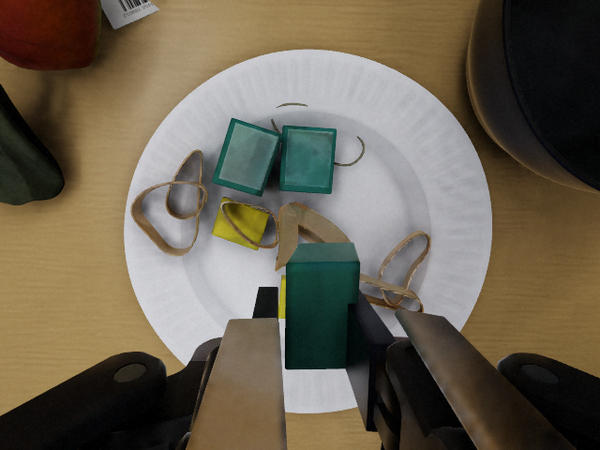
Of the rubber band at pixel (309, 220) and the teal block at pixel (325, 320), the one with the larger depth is the rubber band.
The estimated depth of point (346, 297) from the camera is 89 millimeters.
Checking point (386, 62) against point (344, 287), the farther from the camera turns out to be point (386, 62).
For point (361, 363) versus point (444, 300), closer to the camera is point (361, 363).
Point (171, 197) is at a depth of 180 millimeters.
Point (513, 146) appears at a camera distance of 162 millimeters.
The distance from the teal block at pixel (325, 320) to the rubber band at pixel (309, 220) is 100 millimeters.
